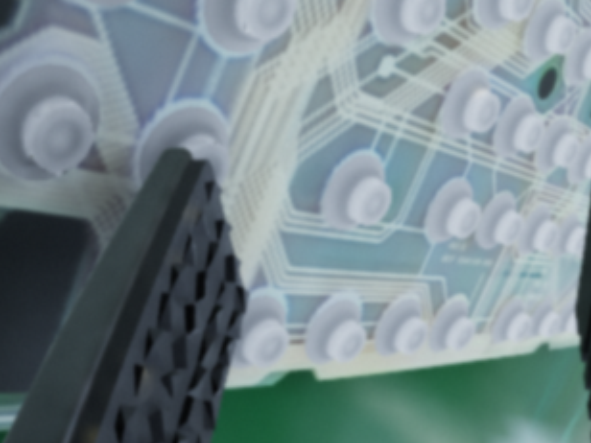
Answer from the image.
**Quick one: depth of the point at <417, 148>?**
11.9 centimetres from the camera.

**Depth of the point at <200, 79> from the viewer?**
I'd estimate 8.5 centimetres.

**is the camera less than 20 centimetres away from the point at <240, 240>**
yes

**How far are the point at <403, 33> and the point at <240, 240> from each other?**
It's about 3.6 centimetres.

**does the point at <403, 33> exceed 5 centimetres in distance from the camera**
yes

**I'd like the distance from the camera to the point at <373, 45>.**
Maybe 10.1 centimetres.

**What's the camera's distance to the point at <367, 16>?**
It's about 9.8 centimetres away.

